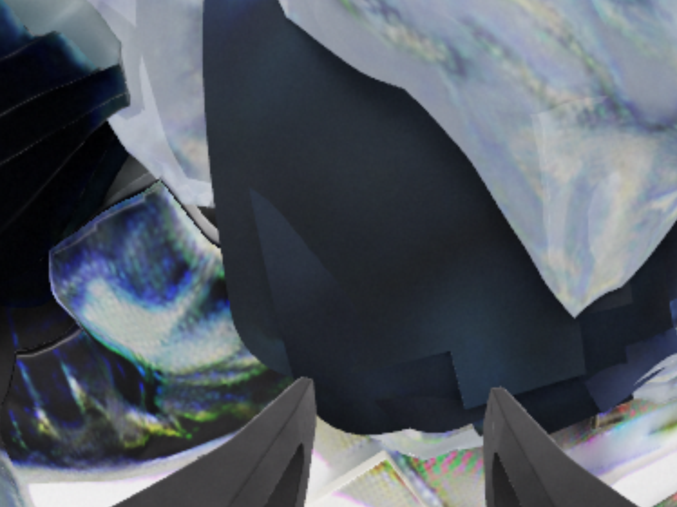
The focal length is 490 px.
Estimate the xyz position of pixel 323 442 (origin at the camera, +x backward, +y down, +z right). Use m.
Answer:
(-0.192, 0.078, -0.008)

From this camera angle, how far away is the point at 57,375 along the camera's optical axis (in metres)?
0.19

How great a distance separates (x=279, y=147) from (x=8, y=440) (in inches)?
7.62

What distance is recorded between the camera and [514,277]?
0.518 ft

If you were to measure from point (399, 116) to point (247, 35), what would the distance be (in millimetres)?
59

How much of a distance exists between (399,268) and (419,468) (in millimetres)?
94

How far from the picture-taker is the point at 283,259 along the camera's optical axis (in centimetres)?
15.7

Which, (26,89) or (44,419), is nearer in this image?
(26,89)

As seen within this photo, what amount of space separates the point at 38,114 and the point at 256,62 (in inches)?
2.90

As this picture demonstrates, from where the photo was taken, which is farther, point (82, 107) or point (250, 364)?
point (250, 364)

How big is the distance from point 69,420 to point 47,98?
140 mm

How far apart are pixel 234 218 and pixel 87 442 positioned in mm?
129

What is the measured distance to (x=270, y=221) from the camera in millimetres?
157

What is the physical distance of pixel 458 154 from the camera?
0.16 m

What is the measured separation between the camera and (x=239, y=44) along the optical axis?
0.15 meters

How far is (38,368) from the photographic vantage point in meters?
0.19

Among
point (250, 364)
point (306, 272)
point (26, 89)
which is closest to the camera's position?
point (26, 89)

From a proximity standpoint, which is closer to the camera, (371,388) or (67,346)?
(371,388)

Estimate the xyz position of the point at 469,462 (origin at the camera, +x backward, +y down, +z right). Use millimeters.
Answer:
(-192, 92, 54)

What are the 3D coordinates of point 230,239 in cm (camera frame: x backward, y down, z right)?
(-15.6, -0.4, -3.5)

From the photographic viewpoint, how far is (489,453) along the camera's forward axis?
0.318ft

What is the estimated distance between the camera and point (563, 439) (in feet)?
0.63

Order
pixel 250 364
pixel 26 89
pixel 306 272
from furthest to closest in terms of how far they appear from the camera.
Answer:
pixel 250 364 > pixel 306 272 > pixel 26 89
